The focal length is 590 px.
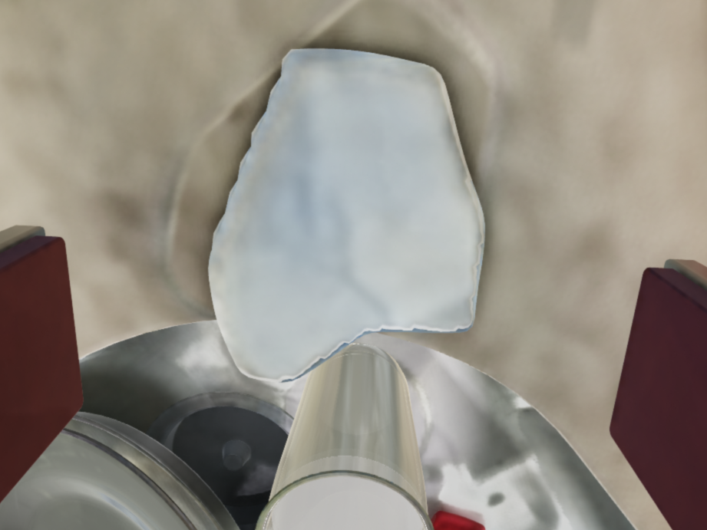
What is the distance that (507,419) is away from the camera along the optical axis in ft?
1.11

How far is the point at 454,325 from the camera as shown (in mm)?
124

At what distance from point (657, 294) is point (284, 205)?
0.07m

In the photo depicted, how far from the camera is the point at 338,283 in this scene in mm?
120

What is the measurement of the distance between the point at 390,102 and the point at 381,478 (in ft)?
0.48

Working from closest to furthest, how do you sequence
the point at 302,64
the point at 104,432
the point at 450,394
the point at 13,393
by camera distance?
the point at 13,393 → the point at 302,64 → the point at 104,432 → the point at 450,394

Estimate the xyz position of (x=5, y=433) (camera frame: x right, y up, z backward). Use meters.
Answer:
(-0.036, -0.017, -0.061)

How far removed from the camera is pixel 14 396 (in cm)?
6.2

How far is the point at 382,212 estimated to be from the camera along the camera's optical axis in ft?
0.37

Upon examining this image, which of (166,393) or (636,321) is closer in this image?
(636,321)

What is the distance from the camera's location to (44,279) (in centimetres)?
6.7

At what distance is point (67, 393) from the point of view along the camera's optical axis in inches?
2.90

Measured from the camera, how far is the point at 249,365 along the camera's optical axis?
0.13m

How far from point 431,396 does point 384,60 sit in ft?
0.86

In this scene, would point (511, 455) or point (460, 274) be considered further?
point (511, 455)

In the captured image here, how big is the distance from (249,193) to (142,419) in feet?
0.92

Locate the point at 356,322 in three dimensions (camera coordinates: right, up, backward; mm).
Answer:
(1, -12, -124)
